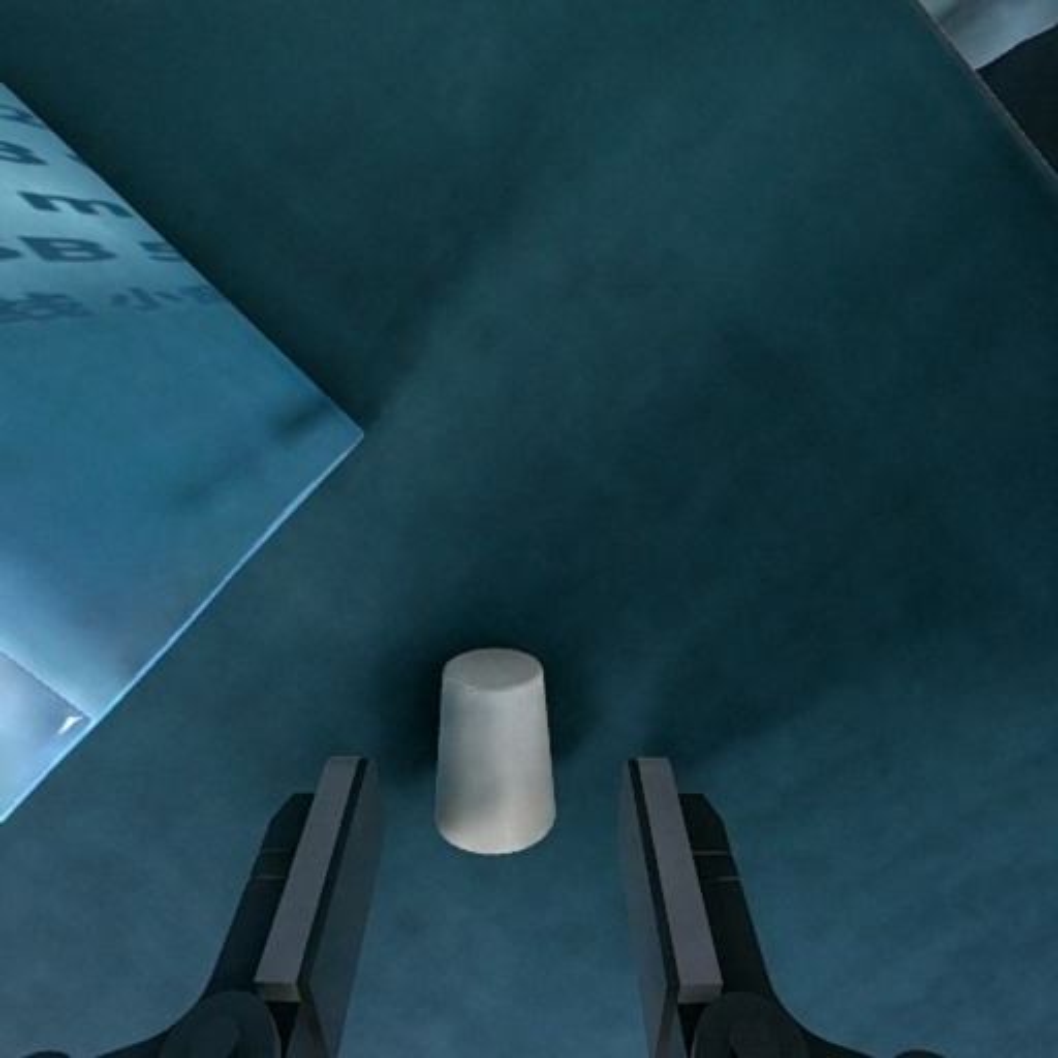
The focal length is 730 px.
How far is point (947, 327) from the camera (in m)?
0.11
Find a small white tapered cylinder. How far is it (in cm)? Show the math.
Position in the image: (505, 782)
Opposite edges: (494, 648), (494, 853)
Span in pixels = 853 − 648 = 205 px
Physical span ≈ 3.2 cm
Depth = focal length × physical span ÷ span in pixels = 730 × 3.2 ÷ 205 = 11.4 cm
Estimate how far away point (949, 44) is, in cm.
9.6
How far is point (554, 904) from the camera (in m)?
0.14
